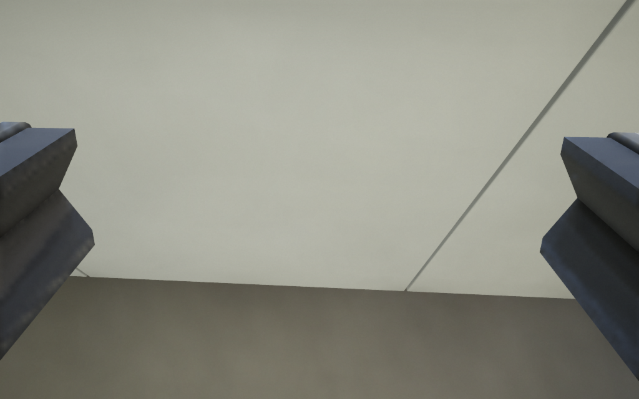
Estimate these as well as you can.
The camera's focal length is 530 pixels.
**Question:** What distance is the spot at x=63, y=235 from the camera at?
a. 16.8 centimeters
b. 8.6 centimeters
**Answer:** b

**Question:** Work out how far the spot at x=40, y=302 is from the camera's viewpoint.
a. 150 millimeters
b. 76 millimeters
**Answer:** b

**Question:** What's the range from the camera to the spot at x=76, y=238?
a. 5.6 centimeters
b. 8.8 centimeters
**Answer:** b

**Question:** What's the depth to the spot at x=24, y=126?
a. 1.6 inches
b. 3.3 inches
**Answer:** b

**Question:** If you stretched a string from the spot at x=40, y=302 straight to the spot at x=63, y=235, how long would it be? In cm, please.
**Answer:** 1.3 centimeters

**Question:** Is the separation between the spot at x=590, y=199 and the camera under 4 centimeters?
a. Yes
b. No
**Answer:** b

